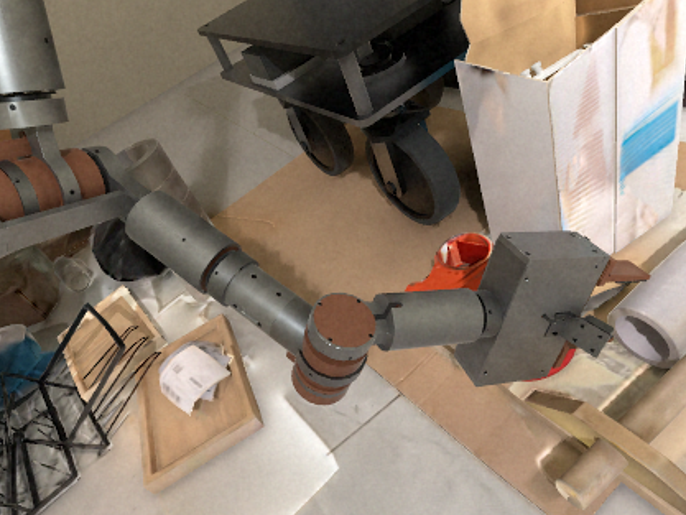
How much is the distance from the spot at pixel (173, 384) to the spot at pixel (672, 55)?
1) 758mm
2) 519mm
1) 758mm
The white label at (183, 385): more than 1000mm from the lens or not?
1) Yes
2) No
2) No
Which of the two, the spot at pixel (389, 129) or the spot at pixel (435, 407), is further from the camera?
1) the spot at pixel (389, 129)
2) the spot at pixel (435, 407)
1) the spot at pixel (389, 129)
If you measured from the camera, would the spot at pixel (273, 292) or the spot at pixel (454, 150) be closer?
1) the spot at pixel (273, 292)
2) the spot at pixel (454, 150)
1) the spot at pixel (273, 292)
